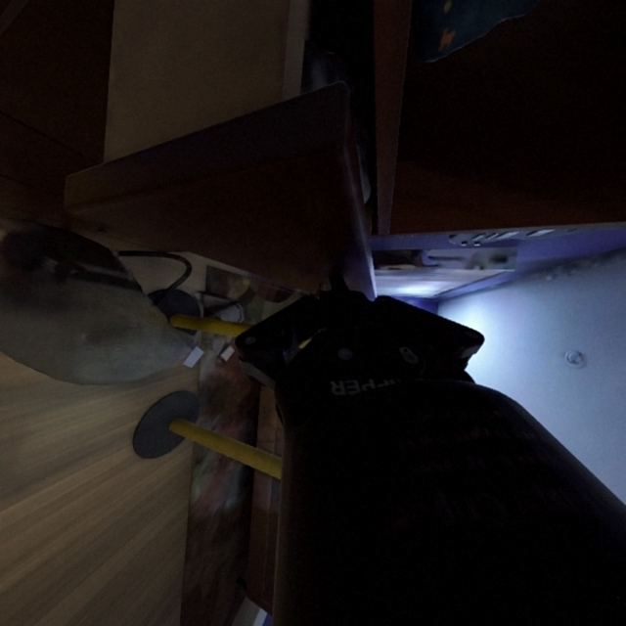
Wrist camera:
- Give me the fingertip distance to point (45, 111).
- ~10.8 inches.
- To center the gripper on point (90, 64), go left or right?
- Left.
- whats the distance to point (4, 78) from the gripper fingers
- ~10.8 inches.
- Let me know the depth of point (90, 64).
- ~4.6 inches.
